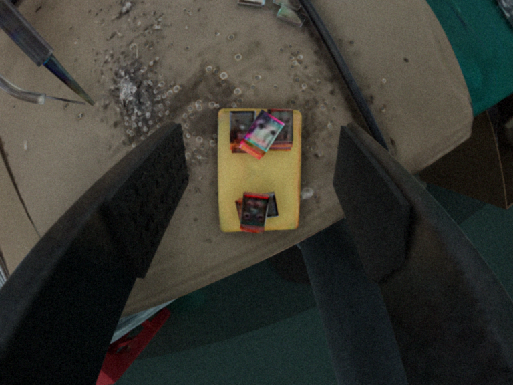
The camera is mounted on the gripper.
How far past the fingertips, in the pointing direction, is the small flat fragment seen at column 289, row 15?
Options: 2 centimeters | 8 centimeters | 4 centimeters | 5 centimeters
5 centimeters
Exercise: find the lateral displacement from the fingertips to the black power cord.
Options: right: 3 centimeters | left: 3 centimeters
right: 3 centimeters
how much further forward from the jaw tips to the small electronic component seen at column 268, row 127
Options: 2 centimeters | 1 centimeter
2 centimeters
How far ahead of the fingertips, along the gripper's axis, is the black power cord?
Options: 4 centimeters | 9 centimeters
4 centimeters
Relative to my fingertips, how far to the side is the spot at pixel column 186, row 127?
Options: right: 4 centimeters | left: 4 centimeters
left: 4 centimeters
